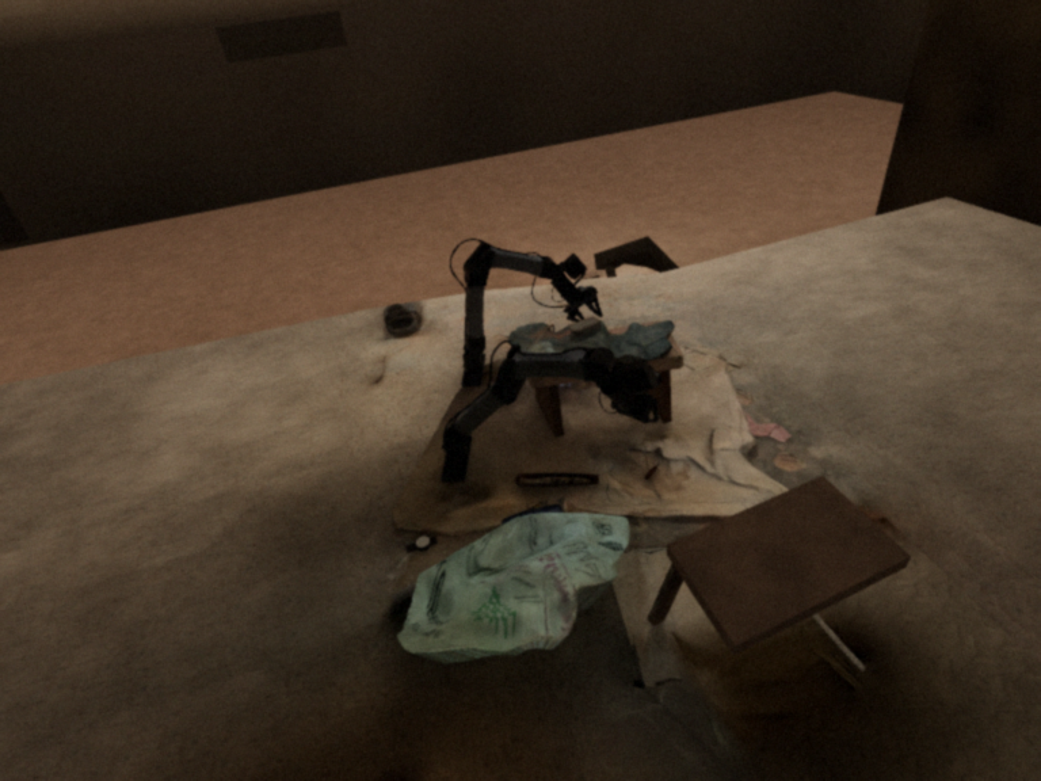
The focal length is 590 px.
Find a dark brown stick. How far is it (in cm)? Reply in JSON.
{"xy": [553, 480], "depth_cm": 160.3}
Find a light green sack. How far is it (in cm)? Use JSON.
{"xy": [511, 572], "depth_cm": 125.2}
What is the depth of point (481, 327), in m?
2.021
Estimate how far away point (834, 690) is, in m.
1.119
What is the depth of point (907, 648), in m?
1.169
